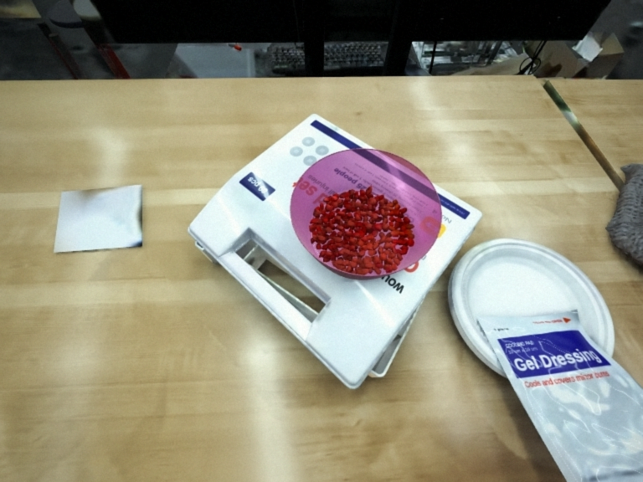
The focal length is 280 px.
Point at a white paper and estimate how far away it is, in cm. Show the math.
Pixel: (84, 222)
Endpoints: (57, 221), (142, 215)
Size in the image = sqrt((142 - 57)^2 + (221 - 215)^2) = 85 px
True size ≈ 10.3 cm
Depth = focal length * true size / size in the image = 280 * 10.3 / 85 = 33.9 cm
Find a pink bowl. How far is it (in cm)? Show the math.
Pixel: (344, 164)
Endpoints: (316, 162), (416, 262)
Size in the image = sqrt((416 - 316)^2 + (262 - 162)^2) = 141 px
True size ≈ 12.1 cm
Depth = focal length * true size / size in the image = 280 * 12.1 / 141 = 24.0 cm
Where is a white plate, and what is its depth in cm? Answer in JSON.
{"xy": [558, 286], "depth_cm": 30.6}
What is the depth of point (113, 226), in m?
0.349
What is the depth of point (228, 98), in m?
0.484
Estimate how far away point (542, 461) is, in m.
0.241
